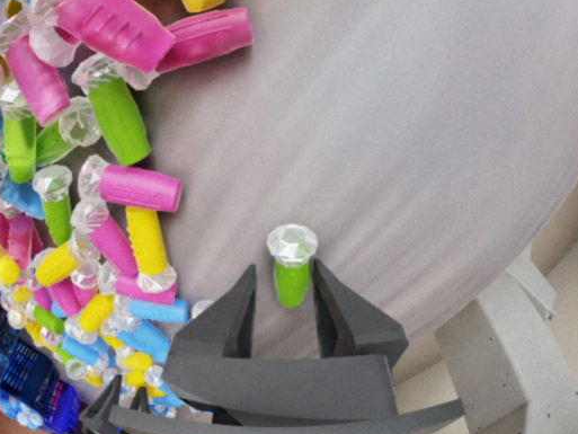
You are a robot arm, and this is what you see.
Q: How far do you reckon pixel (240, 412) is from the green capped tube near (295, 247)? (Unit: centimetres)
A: I get 8.2 centimetres.
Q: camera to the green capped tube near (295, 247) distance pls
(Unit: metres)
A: Close to 0.129 metres.
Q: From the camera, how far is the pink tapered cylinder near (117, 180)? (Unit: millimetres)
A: 108 millimetres from the camera.
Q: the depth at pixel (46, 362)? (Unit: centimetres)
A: 26.1 centimetres or so.
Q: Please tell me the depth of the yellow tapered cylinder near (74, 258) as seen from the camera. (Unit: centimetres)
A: I'd estimate 12.5 centimetres.
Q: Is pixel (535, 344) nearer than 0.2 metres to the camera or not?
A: no
